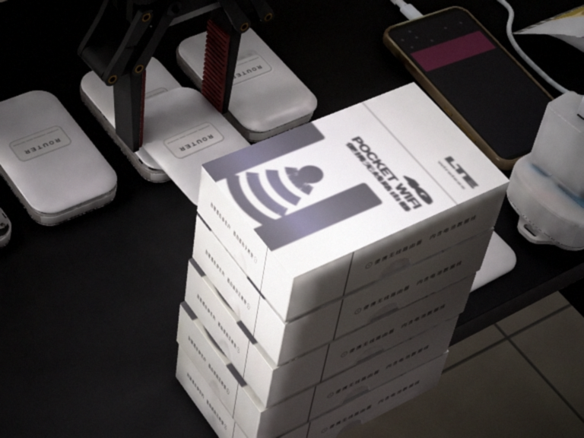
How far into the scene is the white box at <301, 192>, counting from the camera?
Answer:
approx. 720 mm
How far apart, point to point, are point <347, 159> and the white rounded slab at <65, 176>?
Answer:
approx. 266 mm
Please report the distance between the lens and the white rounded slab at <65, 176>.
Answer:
approx. 935 mm
